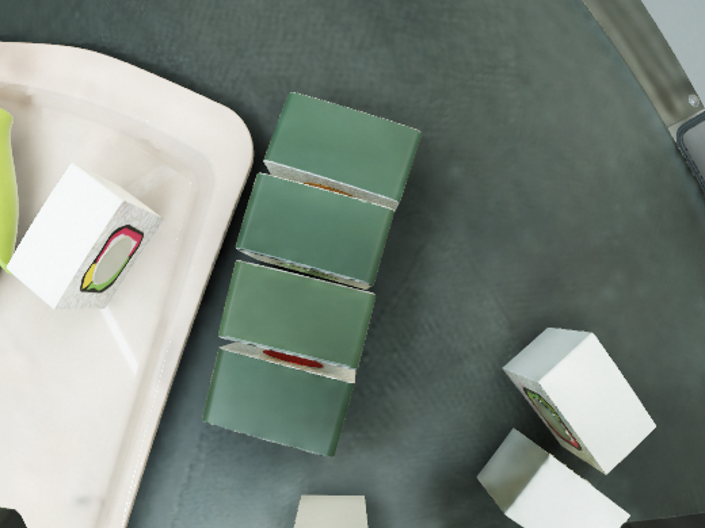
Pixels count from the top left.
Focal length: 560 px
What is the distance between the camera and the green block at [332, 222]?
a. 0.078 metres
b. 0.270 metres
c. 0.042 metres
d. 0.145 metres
d. 0.145 metres
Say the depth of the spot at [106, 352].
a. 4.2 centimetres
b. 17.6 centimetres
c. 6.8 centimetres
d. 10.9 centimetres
b. 17.6 centimetres
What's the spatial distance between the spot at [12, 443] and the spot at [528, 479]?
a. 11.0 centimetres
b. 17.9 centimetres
b. 17.9 centimetres
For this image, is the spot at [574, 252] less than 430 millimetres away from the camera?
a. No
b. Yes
b. Yes
